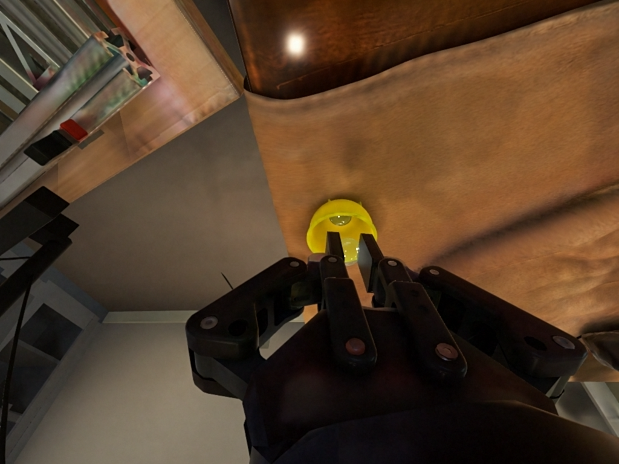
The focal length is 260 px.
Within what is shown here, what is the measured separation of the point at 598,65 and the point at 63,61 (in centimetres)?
35.5

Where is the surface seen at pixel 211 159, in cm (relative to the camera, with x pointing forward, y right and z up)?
(106.7, -39.8, 29.7)

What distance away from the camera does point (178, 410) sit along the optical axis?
58.38 inches

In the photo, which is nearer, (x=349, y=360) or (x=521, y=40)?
(x=349, y=360)

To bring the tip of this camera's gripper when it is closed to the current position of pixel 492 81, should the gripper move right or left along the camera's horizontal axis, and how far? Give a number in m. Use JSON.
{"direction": "right", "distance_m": 0.089}

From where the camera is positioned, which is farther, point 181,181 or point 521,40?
point 181,181

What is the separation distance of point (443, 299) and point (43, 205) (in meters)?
0.424

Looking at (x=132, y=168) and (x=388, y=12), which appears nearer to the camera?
(x=388, y=12)

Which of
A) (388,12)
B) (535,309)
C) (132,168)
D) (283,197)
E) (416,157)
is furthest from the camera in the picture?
(132,168)

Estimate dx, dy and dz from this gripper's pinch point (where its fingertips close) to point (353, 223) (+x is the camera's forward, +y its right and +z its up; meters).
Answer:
(0.077, 0.016, 0.018)

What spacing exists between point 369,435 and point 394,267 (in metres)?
0.094

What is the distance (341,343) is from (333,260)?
0.182 feet

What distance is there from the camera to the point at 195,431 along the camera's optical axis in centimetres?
139.9

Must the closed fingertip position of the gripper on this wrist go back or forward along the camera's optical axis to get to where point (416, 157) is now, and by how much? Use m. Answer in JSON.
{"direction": "forward", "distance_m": 0.029}

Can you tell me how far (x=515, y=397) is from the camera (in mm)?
69

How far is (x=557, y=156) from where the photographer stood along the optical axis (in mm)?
197

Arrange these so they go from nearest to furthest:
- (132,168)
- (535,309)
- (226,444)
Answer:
1. (535,309)
2. (132,168)
3. (226,444)

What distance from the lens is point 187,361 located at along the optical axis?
1.679m

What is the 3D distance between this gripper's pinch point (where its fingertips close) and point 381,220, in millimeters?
87

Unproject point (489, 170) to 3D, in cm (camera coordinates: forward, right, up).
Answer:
(20.7, 14.2, 4.9)

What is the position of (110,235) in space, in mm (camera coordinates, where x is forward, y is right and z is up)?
(1420, -1077, -21)

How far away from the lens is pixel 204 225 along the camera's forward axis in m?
1.329

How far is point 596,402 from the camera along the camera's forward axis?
1.266 meters

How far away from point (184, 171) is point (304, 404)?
1214 mm

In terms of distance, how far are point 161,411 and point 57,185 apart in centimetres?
168.3

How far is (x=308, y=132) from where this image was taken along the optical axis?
0.632 feet

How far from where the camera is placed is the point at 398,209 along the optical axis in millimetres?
237
